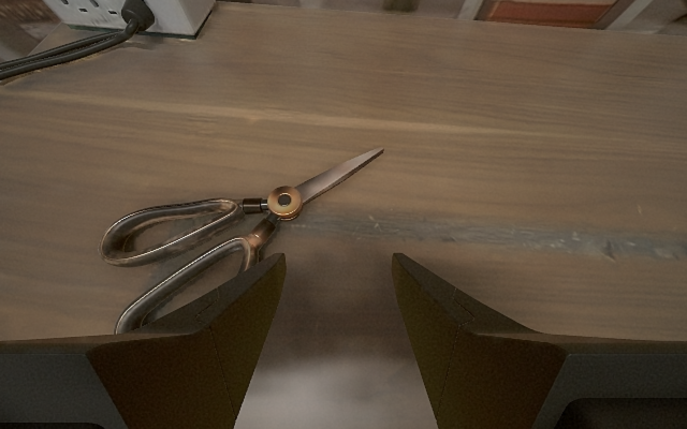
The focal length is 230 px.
<question>whats closer to the camera the scissors seen at column 276, row 205 or point column 29, row 102
A: point column 29, row 102
B: the scissors seen at column 276, row 205</question>
<answer>B: the scissors seen at column 276, row 205</answer>
<question>In this picture, how far from the camera is point column 393, row 321?
A: 25.0 in
B: 11.6 in
C: 5.4 in</question>
<answer>C: 5.4 in</answer>
<question>Point column 413, row 249 closer than point column 643, row 138?
A: Yes
B: No</question>
<answer>A: Yes</answer>
<question>How far does point column 104, row 223 lie from the point of view of this shot?
A: 9.3 in
B: 4.1 in
C: 2.7 in
D: 6.2 in</question>
<answer>D: 6.2 in</answer>
<question>Would you say point column 484, row 164 sits under 10 in away from the camera?
A: No
B: Yes</question>
<answer>B: Yes</answer>
<question>Camera-to-point column 674, row 192 range?
A: 7.0 in
B: 3.3 in</question>
<answer>A: 7.0 in</answer>
<question>Quick check: how far is point column 413, row 249 from the scissors seen at column 276, row 205?
A: 3.9 in
B: 2.2 in
C: 0.7 in
D: 1.3 in</question>
<answer>A: 3.9 in</answer>
